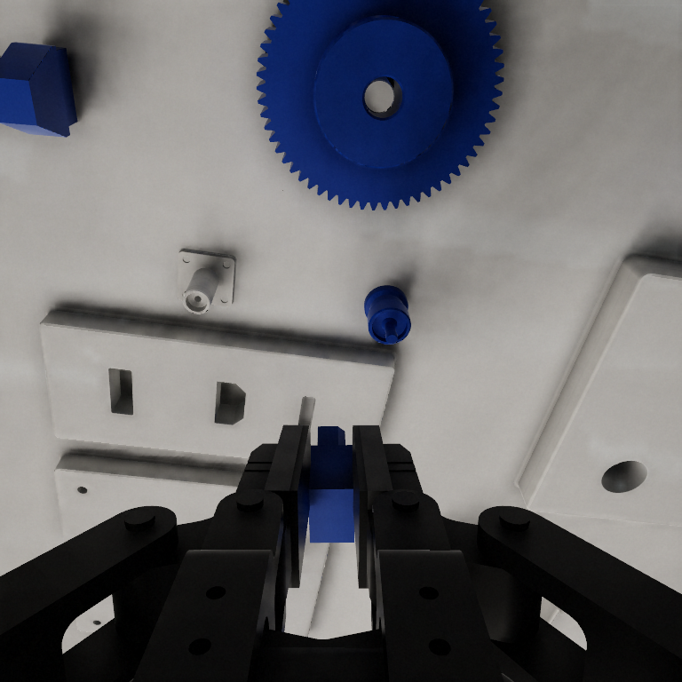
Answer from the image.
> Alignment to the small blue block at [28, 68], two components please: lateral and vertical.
left: 2.7 inches; up: 3.8 inches
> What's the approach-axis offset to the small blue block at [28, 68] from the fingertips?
roughly 0.4 inches
